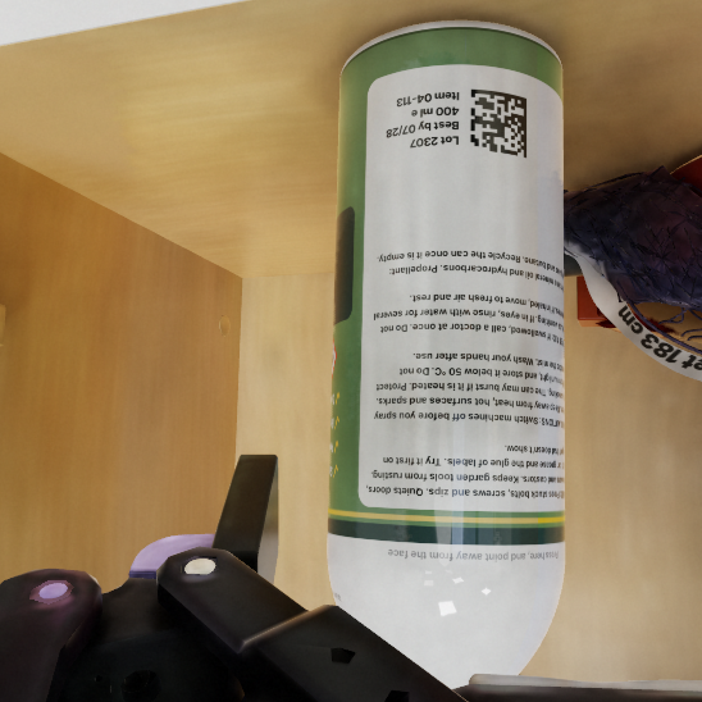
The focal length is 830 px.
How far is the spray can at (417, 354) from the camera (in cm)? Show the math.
True size ~ 6.1 cm
Opposite edges: (331, 354), (563, 354)
Apparent size = 563 - 331 = 232 px
Distance = focal length * true size / apparent size = 830 * 6.1 / 232 = 21.8 cm
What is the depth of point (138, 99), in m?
0.27
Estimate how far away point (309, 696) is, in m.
0.09
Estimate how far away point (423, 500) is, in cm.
20.1
